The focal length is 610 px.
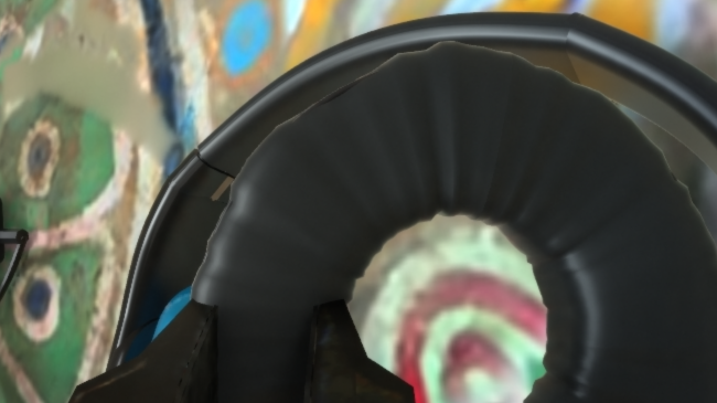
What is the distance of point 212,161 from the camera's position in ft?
0.584

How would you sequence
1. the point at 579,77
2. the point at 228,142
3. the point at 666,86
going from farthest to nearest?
1. the point at 228,142
2. the point at 579,77
3. the point at 666,86

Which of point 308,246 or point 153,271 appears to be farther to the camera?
point 153,271

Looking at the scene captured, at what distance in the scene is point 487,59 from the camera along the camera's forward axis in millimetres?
89

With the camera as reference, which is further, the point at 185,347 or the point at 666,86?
the point at 666,86

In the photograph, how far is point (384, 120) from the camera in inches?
3.43

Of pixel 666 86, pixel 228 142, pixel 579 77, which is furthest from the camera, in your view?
pixel 228 142

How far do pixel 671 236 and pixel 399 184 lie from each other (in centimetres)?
3.8

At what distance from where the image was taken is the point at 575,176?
8.8cm

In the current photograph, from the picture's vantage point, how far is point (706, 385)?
85 mm

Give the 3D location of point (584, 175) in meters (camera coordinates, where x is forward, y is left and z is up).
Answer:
(0.088, -0.032, 0.004)

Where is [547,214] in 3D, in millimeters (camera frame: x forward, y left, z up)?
(88, -27, -2)

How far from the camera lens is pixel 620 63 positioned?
12.5cm

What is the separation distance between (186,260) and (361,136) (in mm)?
116

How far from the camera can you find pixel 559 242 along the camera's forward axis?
89 mm

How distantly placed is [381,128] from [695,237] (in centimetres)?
4.7

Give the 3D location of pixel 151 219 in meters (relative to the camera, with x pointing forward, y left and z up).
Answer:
(0.180, 0.061, -0.005)

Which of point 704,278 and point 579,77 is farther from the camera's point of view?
point 579,77

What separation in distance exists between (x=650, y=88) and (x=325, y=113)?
7.2cm

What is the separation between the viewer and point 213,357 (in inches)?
3.21

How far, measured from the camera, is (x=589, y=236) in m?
0.088
